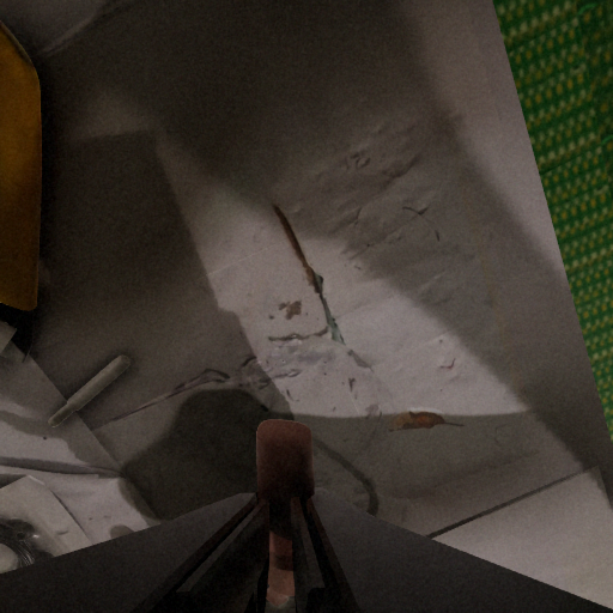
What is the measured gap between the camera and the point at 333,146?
0.825 feet

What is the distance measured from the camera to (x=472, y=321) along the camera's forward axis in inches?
11.52

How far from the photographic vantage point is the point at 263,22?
230 millimetres

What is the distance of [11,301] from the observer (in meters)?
0.244

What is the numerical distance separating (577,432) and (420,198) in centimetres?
20.2

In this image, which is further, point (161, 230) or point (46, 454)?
point (46, 454)

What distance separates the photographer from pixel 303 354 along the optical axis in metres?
0.287

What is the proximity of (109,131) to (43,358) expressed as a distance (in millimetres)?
132

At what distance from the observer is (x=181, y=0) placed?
0.731 feet

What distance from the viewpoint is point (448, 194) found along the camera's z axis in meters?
0.266

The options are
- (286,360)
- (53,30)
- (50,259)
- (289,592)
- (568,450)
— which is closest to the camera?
(289,592)

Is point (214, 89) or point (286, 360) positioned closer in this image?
point (214, 89)

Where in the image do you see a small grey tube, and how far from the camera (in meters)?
(89, 388), 0.269 meters

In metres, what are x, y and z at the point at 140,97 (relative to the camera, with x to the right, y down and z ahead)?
(-0.081, -0.103, 0.234)

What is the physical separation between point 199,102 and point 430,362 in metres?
0.199

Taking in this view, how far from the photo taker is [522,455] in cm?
32.9

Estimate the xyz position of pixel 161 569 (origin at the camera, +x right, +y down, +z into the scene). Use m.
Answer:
(-0.012, 0.021, 0.039)

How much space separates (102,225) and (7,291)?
2.24 inches
